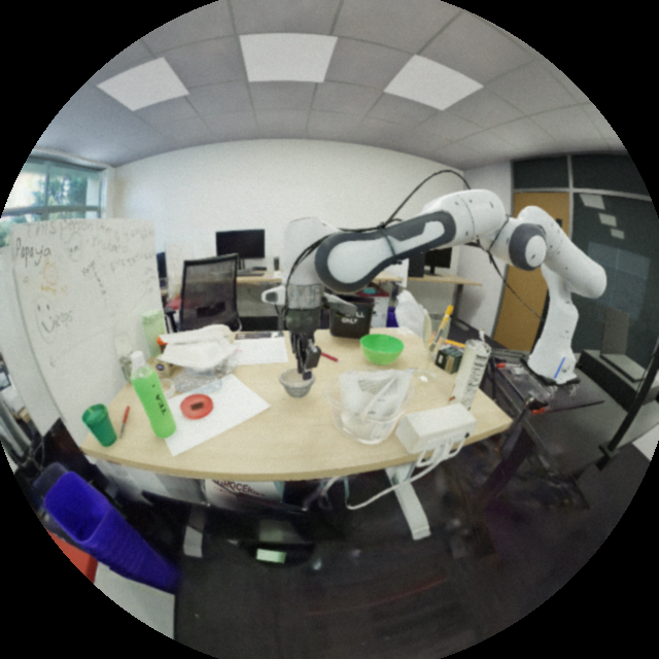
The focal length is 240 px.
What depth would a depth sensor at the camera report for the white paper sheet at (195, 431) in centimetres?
46.4
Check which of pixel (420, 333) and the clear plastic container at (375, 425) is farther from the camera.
pixel (420, 333)
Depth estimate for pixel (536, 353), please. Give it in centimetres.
57.0
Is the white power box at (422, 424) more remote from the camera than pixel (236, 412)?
No.
